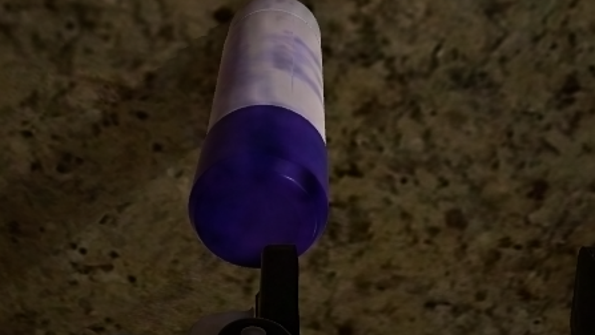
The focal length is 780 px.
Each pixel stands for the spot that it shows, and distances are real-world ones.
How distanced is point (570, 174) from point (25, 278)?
0.814 ft

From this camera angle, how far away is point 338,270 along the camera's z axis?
357mm

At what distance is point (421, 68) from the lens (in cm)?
30.0

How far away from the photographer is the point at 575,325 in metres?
0.165

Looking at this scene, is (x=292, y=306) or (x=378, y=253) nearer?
(x=292, y=306)

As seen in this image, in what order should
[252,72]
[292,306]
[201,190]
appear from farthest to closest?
[252,72] > [201,190] > [292,306]

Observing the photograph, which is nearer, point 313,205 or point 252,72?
point 313,205

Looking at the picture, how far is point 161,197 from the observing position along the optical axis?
0.334m

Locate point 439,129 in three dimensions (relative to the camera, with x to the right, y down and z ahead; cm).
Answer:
(5.7, -1.5, 31.5)

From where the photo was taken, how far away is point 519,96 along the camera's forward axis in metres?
0.306

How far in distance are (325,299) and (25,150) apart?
15.1 cm

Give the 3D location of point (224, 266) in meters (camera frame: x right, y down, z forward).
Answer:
(-0.034, 0.046, 0.356)

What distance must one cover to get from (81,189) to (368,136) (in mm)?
124

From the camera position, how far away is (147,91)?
305mm

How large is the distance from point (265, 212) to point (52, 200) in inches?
6.73

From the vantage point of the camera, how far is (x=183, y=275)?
1.178 feet

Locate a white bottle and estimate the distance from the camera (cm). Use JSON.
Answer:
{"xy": [286, 75], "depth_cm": 23.0}

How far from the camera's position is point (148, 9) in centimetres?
28.6
